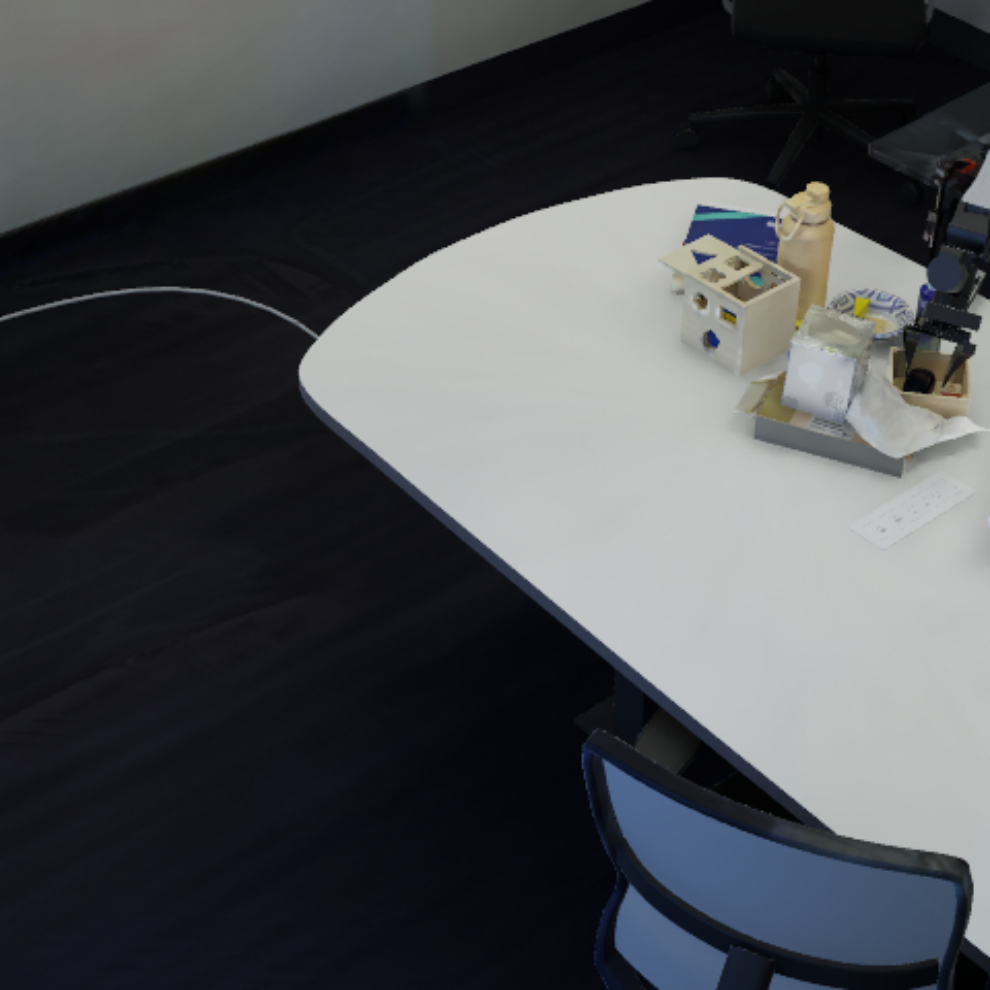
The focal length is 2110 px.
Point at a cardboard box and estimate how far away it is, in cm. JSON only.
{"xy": [799, 436], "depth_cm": 337.4}
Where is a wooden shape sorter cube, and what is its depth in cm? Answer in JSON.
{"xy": [766, 328], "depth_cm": 353.5}
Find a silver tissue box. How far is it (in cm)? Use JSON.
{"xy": [842, 339], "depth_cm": 332.8}
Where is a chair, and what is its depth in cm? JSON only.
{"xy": [801, 23], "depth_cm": 519.4}
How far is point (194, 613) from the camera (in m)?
4.12
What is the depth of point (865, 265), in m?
3.85
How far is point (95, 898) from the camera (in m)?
3.55
